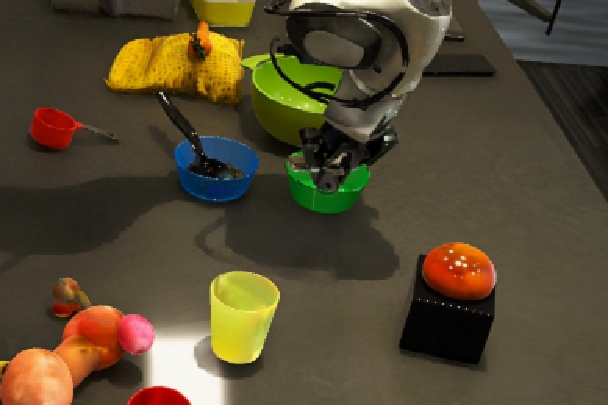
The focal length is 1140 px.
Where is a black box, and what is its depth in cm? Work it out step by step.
Position in the image: (441, 286)
Edge pixels: (439, 357), (463, 244)
Span in pixels = sqrt((463 - 439)^2 + (357 - 244)^2) = 116 px
Physical span ≈ 13.6 cm
Distance = focal length * physical span / span in pixels = 1140 * 13.6 / 116 = 133.7 cm
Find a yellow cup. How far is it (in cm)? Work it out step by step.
Position in the image: (246, 291)
Edge pixels: (245, 272), (245, 362)
Span in pixels = 362 - 272 = 90 px
Physical span ≈ 10.3 cm
Distance = focal length * physical span / span in pixels = 1140 * 10.3 / 90 = 130.5 cm
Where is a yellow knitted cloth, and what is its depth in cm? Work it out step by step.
Position in the image: (178, 75)
Edge pixels: (114, 57), (243, 71)
Span in pixels = sqrt((243 - 114)^2 + (71 - 57)^2) = 130 px
Physical span ≈ 21.5 cm
Distance = focal length * physical span / span in pixels = 1140 * 21.5 / 130 = 188.5 cm
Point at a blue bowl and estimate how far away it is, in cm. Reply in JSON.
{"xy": [250, 163], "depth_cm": 161.2}
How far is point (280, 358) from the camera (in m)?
1.320
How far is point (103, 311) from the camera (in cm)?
124.5
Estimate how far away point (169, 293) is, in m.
1.399
